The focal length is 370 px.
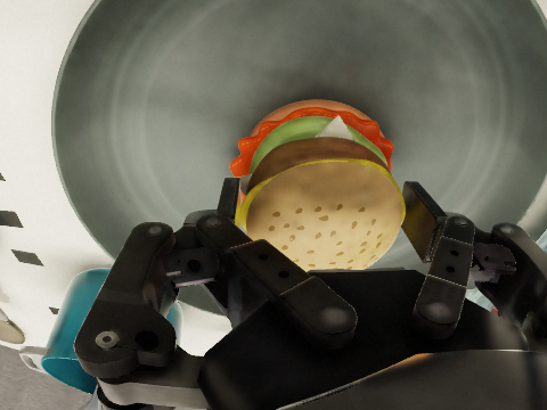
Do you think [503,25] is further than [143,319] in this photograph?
Yes

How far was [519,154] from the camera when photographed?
173 mm

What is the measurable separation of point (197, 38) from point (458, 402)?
15.2 centimetres

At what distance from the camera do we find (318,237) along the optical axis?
0.14m

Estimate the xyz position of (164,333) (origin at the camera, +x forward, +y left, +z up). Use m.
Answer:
(0.077, 0.024, -0.029)

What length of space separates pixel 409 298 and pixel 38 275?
314 millimetres

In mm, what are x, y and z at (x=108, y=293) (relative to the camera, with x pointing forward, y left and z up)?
(86, 42, -23)

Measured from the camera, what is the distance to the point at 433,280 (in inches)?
3.44

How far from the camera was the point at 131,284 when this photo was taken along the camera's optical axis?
0.295 ft

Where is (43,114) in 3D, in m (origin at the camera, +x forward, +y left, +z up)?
(0.169, 0.125, 0.048)

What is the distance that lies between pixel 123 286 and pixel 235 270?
0.03 meters

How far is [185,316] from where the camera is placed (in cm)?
32.1

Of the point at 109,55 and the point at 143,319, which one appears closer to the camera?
the point at 143,319

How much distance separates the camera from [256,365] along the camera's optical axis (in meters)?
0.07

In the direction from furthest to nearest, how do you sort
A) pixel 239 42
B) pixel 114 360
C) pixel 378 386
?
pixel 239 42
pixel 114 360
pixel 378 386

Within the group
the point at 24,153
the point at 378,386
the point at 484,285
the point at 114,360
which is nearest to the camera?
the point at 378,386

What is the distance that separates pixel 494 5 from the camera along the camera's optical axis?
0.12m

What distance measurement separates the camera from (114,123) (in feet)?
0.55

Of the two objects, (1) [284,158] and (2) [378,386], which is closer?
(2) [378,386]

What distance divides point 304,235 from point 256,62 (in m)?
0.08

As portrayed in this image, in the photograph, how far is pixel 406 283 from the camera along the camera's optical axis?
0.10 m

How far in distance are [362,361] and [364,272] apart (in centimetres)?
3.3

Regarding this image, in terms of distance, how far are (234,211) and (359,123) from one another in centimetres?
6.9
